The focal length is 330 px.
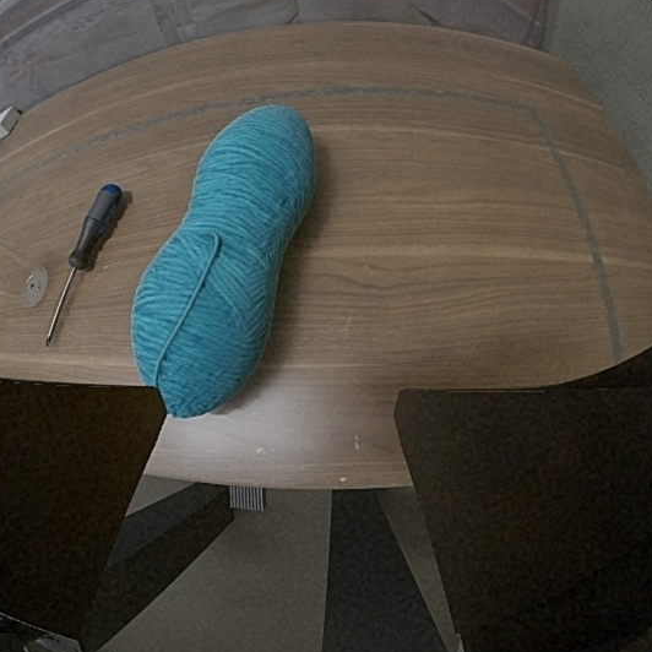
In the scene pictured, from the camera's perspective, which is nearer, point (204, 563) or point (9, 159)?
point (9, 159)

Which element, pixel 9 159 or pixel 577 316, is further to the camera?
pixel 9 159

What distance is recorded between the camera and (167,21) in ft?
1.240

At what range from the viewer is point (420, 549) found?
984mm

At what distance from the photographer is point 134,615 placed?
36.6cm

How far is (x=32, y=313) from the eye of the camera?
0.311 m

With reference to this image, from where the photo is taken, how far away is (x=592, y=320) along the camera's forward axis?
288 mm

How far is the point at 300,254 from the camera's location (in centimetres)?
31.3

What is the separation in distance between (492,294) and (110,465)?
32.7 cm

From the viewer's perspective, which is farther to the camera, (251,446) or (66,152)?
(66,152)

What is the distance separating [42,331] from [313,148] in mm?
389

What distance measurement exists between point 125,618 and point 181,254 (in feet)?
2.114

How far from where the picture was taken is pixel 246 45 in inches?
16.46

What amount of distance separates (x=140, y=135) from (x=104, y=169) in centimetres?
7.3

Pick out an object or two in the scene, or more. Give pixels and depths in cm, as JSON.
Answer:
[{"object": "white box", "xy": [6, 124], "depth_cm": 41.1}, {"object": "clear bottle", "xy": [0, 267], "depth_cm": 23.4}, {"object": "screwdriver", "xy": [113, 197], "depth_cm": 31.3}, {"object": "turquoise yarn", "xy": [217, 297], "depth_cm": 21.2}]

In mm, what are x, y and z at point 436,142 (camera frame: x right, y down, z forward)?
(139, -223, 345)

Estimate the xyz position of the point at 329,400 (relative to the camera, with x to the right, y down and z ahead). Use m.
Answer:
(0.003, 0.064, 0.280)

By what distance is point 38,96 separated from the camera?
0.433 metres
